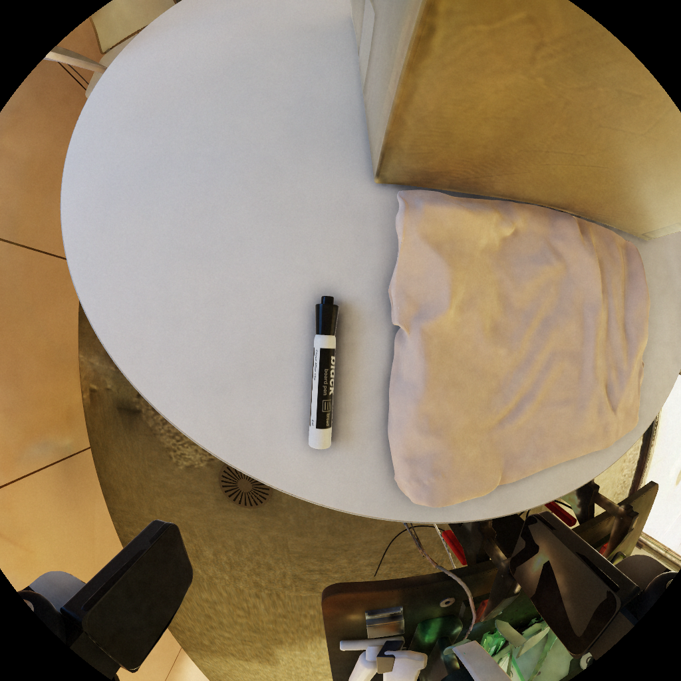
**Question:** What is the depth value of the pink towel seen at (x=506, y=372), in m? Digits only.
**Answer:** 0.232

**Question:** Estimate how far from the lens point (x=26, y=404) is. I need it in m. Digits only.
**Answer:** 0.590

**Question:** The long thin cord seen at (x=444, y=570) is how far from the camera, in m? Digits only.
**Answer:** 0.219

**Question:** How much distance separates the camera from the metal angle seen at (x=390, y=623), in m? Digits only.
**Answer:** 0.202

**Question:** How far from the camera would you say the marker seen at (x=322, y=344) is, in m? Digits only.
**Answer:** 0.214

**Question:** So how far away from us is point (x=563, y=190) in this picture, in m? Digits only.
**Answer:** 0.193

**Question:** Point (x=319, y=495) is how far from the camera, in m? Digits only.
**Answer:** 0.233

